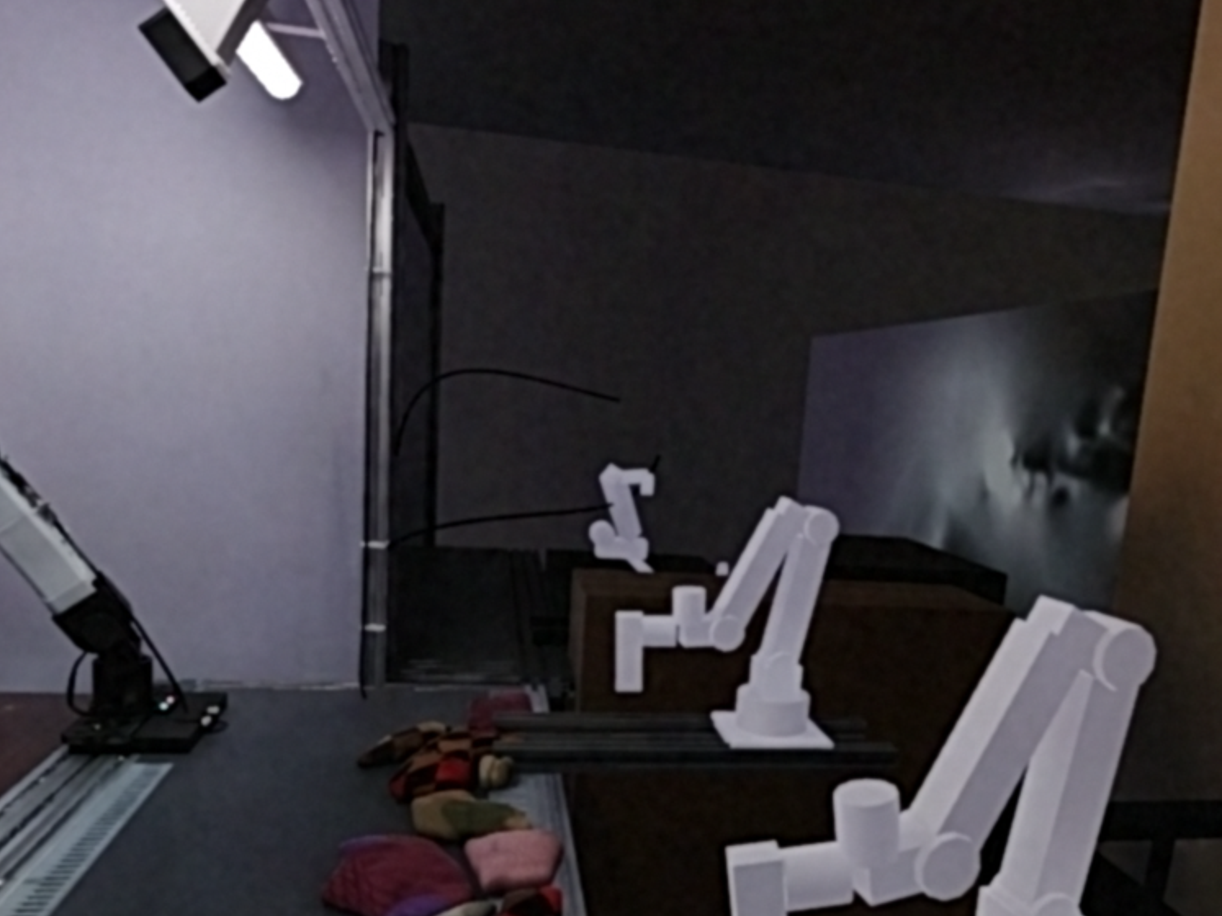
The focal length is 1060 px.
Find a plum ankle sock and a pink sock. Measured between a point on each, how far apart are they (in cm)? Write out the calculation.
Plum ankle sock: pixel (417, 879), depth ≈ 89.3 cm
Pink sock: pixel (494, 871), depth ≈ 90.4 cm
Difference across the image ≈ 6.2 cm
Depth difference = 90.4 - 89.3 = 1.1 cm
Straight-line distance = √(difference across the image² + depth difference²) = √(6.2² + 1.1²) = 6.3 cm
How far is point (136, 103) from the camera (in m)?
1.321
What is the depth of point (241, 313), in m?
1.387
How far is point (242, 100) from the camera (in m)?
1.342
